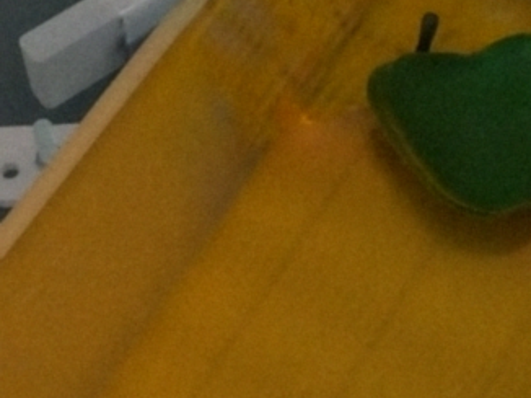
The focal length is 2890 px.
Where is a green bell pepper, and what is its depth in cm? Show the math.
Location: (517, 144)
Edge pixels: (452, 206), (486, 45)
Size in the image = √((486 − 452)² + (206 − 45)²) = 165 px
Actual size ≈ 6.2 cm
Distance = focal length × actual size / size in the image = 2890 × 6.2 / 165 = 108.6 cm
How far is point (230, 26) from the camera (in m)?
1.066
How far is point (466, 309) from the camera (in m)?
1.056
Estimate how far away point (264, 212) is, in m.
1.074
